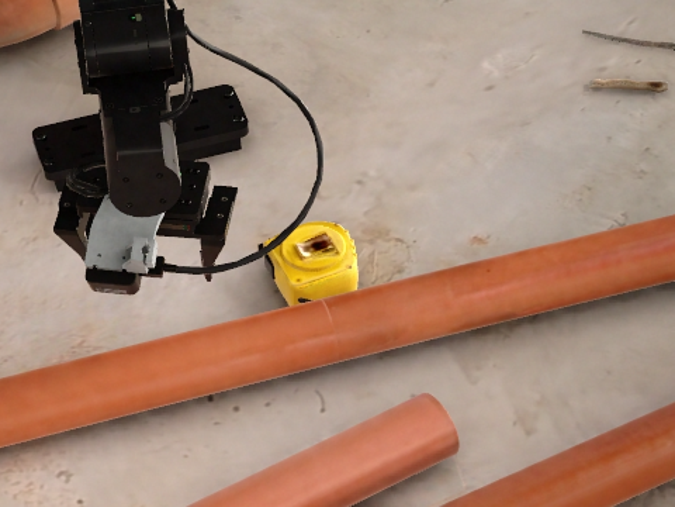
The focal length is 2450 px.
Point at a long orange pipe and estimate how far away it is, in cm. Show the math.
Position in the image: (118, 382)
Endpoints: (216, 324), (232, 388)
Size in pixels = √((232 − 216)² + (388 − 324)²) = 66 px
True size ≈ 5.6 cm
Depth = focal length × true size / size in pixels = 2450 × 5.6 / 66 = 207.9 cm
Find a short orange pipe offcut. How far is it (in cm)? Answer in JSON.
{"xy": [404, 449], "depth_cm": 198.5}
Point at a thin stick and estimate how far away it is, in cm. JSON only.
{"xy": [637, 41], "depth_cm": 240.6}
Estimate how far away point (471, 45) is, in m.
2.42
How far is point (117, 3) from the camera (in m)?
1.90
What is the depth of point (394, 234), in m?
2.24
